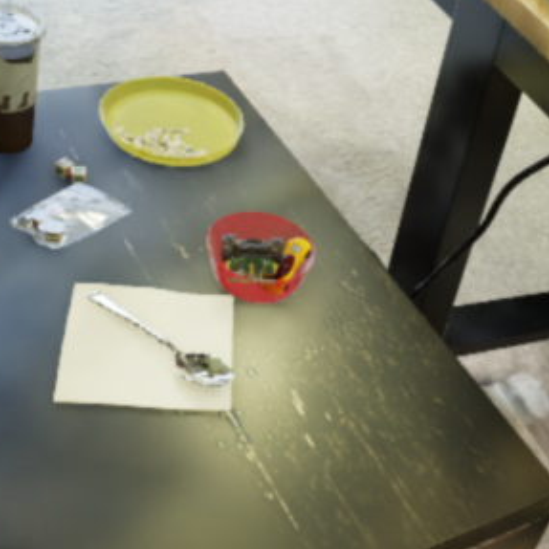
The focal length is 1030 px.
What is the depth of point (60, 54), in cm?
212.5
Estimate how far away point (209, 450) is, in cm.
96.9
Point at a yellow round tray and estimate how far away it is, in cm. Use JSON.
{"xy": [219, 119], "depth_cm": 137.0}
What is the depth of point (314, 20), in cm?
248.2
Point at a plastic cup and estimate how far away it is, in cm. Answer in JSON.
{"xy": [2, 123], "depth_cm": 119.1}
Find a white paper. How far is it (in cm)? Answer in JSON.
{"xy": [94, 366], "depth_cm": 101.1}
